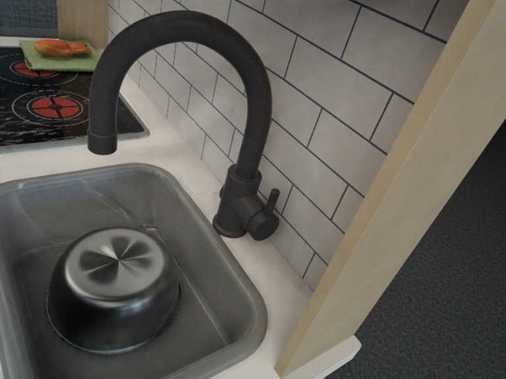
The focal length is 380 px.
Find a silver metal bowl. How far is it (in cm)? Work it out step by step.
Pixel: (108, 295)
Edge pixels: (47, 290), (180, 290)
Size in the image = 180 - 47 = 133 px
Physical size ~ 11.0 cm
Depth = focal length * physical size / size in the image = 380 * 11.0 / 133 = 31.4 cm
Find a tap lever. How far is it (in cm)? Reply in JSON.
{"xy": [263, 227], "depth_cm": 33.0}
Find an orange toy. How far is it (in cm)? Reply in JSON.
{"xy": [40, 45], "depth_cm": 54.5}
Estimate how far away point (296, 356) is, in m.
0.257
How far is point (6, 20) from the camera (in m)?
0.663
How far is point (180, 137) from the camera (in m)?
0.495
